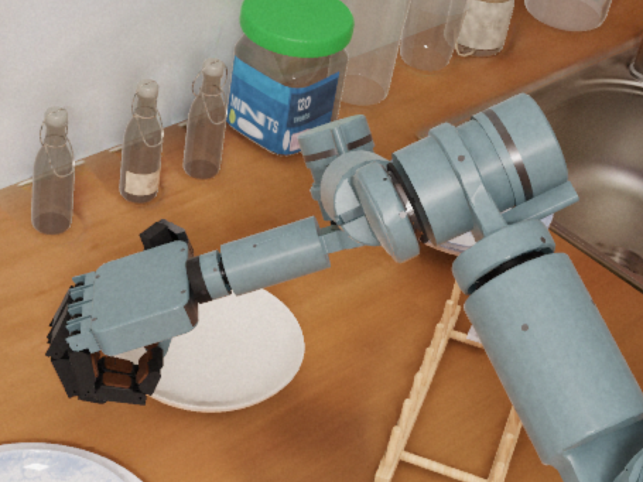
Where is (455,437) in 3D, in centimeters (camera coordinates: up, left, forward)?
(-19.7, -13.5, 146.9)

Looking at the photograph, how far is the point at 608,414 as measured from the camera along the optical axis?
3.110 feet

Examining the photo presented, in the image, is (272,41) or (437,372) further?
(272,41)

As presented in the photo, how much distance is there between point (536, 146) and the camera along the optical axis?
1.011 meters

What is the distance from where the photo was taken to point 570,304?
0.976 m

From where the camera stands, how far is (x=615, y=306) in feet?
5.492

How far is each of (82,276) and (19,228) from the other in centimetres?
31.2

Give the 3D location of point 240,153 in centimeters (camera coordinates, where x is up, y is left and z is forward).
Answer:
(10.8, 9.9, 180.2)

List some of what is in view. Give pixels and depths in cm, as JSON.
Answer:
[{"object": "swing top bottle", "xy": [204, 134], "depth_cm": 170.5}, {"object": "light wooden dish rack", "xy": [423, 376], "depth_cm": 144.1}]

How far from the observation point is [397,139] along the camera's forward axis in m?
1.879

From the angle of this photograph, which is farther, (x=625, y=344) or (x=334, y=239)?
(x=625, y=344)

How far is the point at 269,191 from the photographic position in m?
1.749

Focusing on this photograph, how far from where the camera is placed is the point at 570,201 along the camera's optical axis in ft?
3.378

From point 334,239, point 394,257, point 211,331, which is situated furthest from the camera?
point 211,331

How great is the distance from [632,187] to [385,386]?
77.9 centimetres

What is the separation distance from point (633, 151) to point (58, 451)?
110.0cm

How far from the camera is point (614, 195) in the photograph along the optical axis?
215.0 centimetres

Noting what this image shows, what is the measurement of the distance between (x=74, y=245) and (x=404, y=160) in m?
0.685
